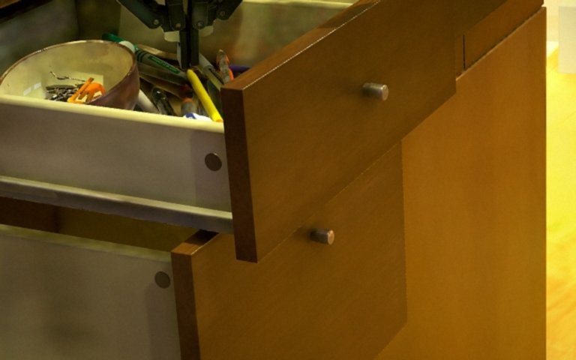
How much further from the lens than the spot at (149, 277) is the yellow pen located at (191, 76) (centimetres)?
Roughly 20.2 cm
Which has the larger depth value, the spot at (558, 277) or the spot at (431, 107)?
The spot at (558, 277)
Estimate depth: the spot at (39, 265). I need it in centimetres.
Roughly 106.4 cm
